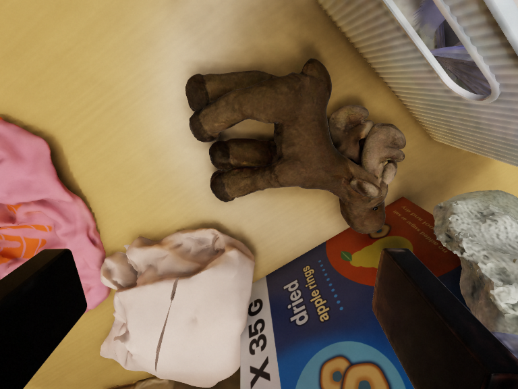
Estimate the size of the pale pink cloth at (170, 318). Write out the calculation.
Physical size ≈ 17.6 cm
Edges: (162, 378), (183, 230)
Size in the image = √((183 − 162)² + (378 − 230)²) = 149 px
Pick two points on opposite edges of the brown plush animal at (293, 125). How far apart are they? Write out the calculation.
Physical size ≈ 11.0 cm
Edges: (280, 187), (309, 59)
Size in the image = √((309 − 280)² + (187 − 59)²) = 131 px
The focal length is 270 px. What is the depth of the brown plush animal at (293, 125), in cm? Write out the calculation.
Depth = focal length × physical size / size in the image = 270 × 11.0 / 131 = 22.7 cm
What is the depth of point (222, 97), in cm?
22.6
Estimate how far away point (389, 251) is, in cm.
7.1
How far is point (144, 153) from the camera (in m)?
0.276
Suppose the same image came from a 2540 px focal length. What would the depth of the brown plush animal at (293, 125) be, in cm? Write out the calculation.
Depth = focal length × physical size / size in the image = 2540 × 11.0 / 131 = 213.3 cm
